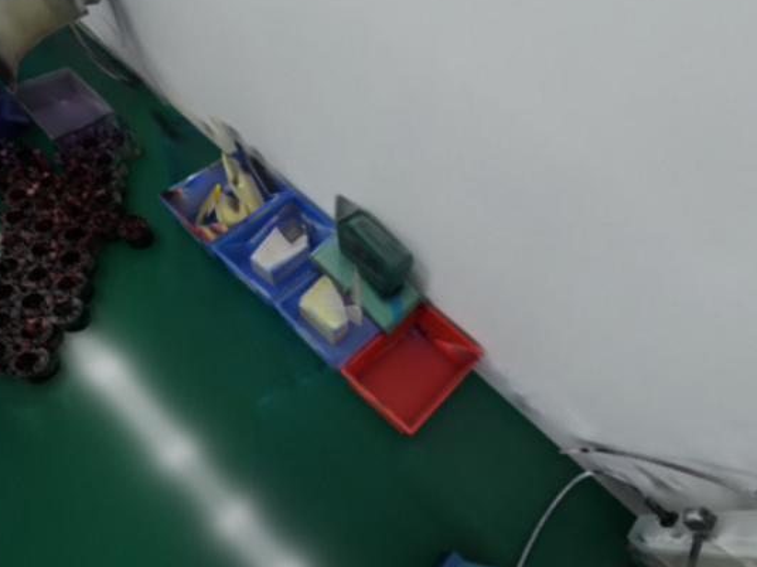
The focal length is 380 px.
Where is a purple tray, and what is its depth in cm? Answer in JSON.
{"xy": [71, 96], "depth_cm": 79.9}
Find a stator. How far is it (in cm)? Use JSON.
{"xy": [21, 304], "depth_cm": 56.3}
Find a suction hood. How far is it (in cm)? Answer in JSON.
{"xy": [4, 33], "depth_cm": 61.4}
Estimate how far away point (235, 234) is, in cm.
62.6
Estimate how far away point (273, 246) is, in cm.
65.6
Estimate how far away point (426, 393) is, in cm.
61.4
